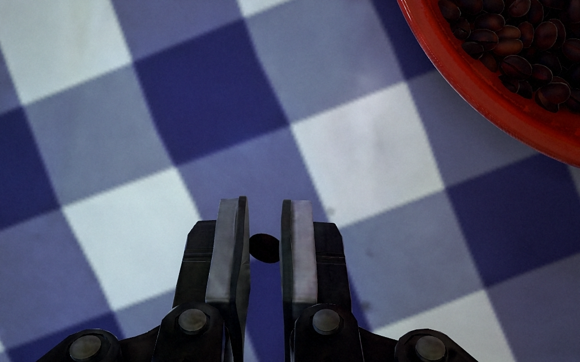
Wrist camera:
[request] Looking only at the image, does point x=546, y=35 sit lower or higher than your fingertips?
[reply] Point x=546, y=35 is higher in the image.
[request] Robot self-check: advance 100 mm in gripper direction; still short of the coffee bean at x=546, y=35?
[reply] no
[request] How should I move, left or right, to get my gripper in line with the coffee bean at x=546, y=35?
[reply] That's right.
